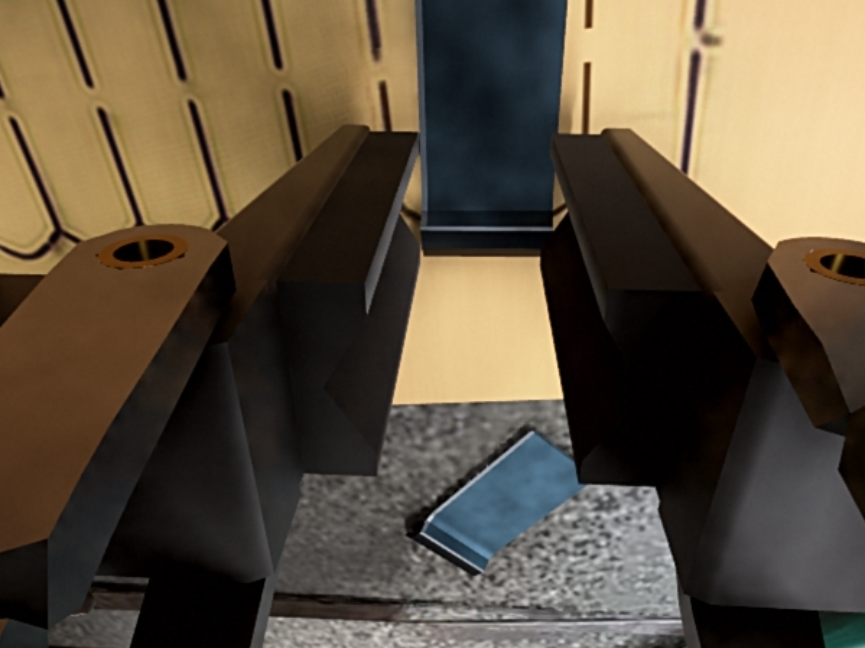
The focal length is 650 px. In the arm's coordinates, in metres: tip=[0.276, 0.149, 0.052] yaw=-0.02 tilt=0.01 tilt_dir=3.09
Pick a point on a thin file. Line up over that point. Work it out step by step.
Thin file: pixel (656, 625)
Spot straight below the gripper: (483, 176)
Gap right in the picture ≈ 0.060 m
Gap up in the picture ≈ -0.148 m
Picture right, in the arm's axes = (cos(yaw), sin(yaw)) = (cos(-0.02), sin(-0.02)) = (1.000, -0.020)
Picture up, in the arm's axes = (-sin(yaw), cos(yaw)) = (0.020, 1.000)
Move = gap right × picture right + gap up × picture up = 0.060 × (1.000, -0.020) + (-0.148) × (0.020, 1.000) = (0.057, -0.149) m
Target = tip + move = (0.276, 0.149) + (0.057, -0.149) = (0.333, 0.000) m
Length of the move = √(0.057² + (-0.149)²) = 0.160 m
Already lined up (within 0.02 m)? 0.160 ≥ 0.02, so no
